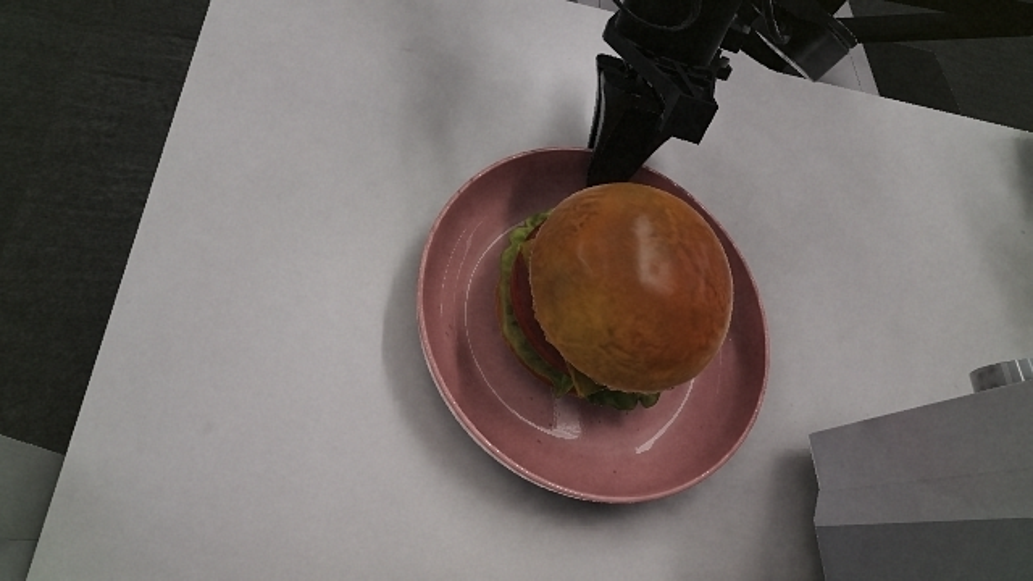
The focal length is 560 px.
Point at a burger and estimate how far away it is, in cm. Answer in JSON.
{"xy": [630, 260], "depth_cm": 24.5}
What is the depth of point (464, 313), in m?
0.320
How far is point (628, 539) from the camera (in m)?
0.300
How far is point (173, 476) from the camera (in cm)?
25.7
